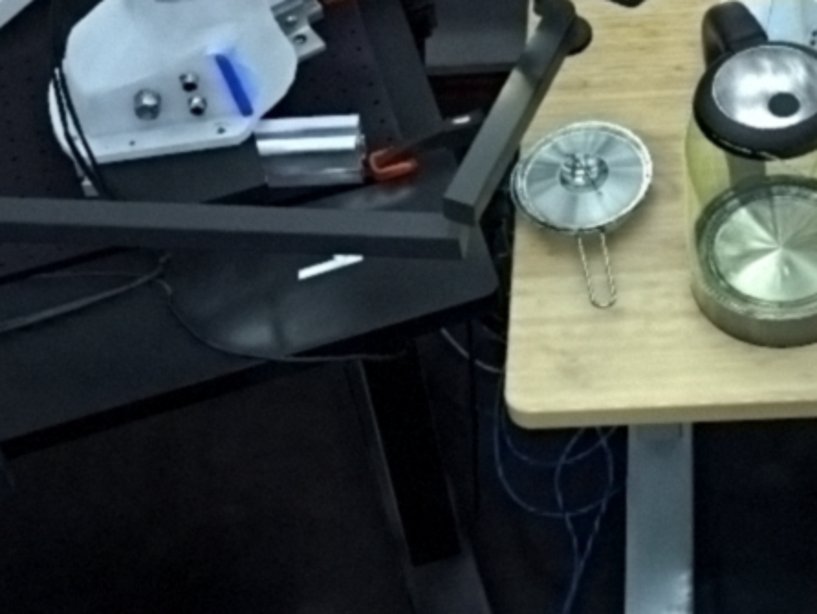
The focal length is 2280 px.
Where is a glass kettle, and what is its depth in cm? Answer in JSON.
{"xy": [784, 143], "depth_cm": 173.0}
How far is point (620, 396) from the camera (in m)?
1.856
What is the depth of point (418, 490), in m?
2.506
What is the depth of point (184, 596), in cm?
263.9
